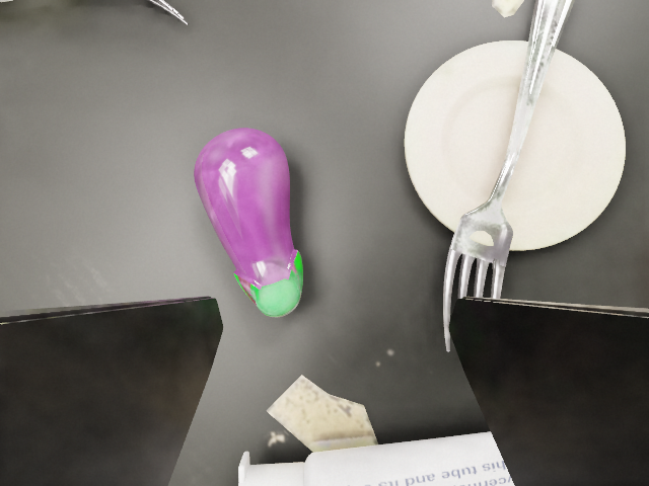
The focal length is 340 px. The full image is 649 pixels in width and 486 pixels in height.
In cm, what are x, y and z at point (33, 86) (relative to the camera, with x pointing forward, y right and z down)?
(17.4, -14.7, -7.9)

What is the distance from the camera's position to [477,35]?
165mm

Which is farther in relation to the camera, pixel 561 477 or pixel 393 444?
pixel 393 444

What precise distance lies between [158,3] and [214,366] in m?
0.180

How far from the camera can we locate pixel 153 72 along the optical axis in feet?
0.563

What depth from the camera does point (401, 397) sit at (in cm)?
15.4

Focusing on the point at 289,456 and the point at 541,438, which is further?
the point at 289,456

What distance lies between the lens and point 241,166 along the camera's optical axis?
0.420 feet

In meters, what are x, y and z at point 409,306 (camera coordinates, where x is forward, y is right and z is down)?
(0.157, 0.038, 0.029)

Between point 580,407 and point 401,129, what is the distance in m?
0.139

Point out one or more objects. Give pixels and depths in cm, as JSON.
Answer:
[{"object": "purple eggplant toy", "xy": [235, 205], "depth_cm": 13.0}, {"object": "silver fork", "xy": [555, 14], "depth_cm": 15.6}]

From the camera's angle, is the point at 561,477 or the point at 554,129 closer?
the point at 561,477

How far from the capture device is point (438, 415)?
0.153m

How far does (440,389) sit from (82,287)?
0.570 ft

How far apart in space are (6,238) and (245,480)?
161 mm

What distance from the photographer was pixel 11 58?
0.176 meters

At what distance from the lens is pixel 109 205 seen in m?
0.168

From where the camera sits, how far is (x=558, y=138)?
15.7 centimetres
